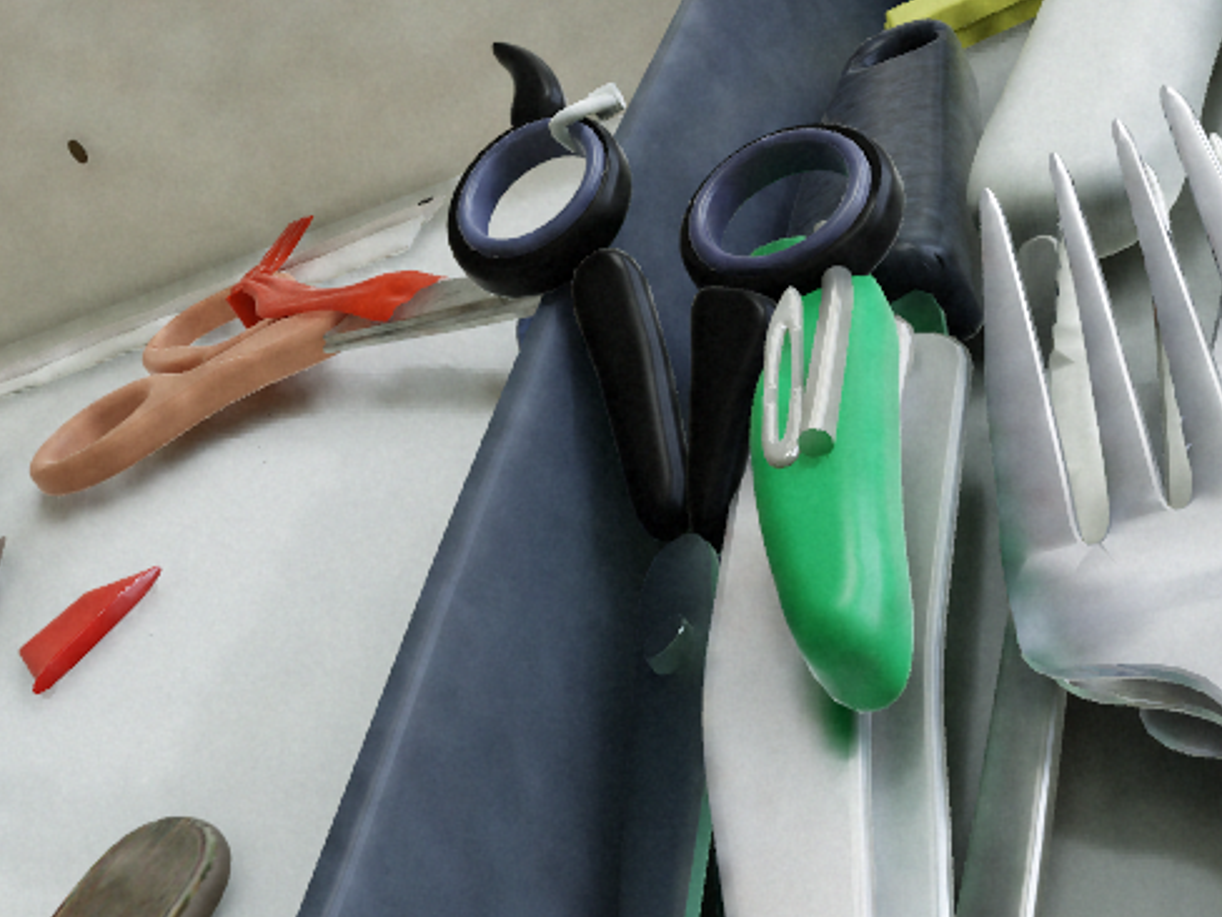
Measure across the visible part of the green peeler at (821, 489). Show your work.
True size ~ 1.4 cm
Edge pixels: (754, 493), (901, 486)
Apparent size = sqrt((901 - 754)**2 + (493 - 486)**2) = 147 px
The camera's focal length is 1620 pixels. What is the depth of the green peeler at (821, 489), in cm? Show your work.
Distance = focal length * true size / apparent size = 1620 * 1.4 / 147 = 15.4 cm
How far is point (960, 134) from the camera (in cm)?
25.5
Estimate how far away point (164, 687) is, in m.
0.295
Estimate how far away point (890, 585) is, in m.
0.146
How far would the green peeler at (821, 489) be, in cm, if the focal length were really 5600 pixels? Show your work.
Distance = focal length * true size / apparent size = 5600 * 1.4 / 147 = 53.3 cm
